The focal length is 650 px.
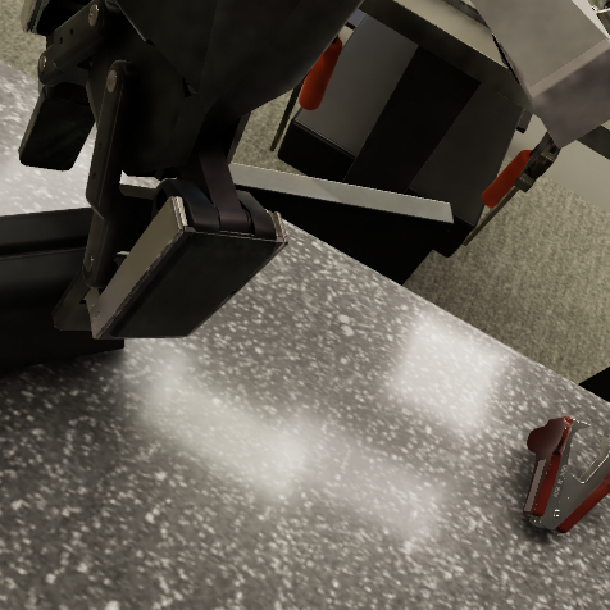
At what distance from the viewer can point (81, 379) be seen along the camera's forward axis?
0.963ft

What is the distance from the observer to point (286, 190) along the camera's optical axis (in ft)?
1.420

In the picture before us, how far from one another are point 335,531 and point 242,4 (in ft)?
0.741

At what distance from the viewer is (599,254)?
175.9cm

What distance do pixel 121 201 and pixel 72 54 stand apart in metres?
0.053

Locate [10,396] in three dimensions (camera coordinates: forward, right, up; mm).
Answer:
(280, -130, -41)

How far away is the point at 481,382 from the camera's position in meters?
0.362

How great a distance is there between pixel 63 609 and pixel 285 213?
0.284 m

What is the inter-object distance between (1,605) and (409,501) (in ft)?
0.607

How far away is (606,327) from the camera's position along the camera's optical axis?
163.7cm

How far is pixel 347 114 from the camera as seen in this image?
1310 millimetres

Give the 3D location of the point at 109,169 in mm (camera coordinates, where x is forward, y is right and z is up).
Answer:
(189, -57, 38)

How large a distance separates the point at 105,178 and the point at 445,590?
0.235 meters

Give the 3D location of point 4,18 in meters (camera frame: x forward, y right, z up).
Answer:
(1.540, -0.701, 0.660)

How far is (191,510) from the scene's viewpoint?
11.00 inches

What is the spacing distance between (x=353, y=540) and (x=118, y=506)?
10.7cm

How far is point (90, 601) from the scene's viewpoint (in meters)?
0.249

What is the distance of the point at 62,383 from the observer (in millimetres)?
290
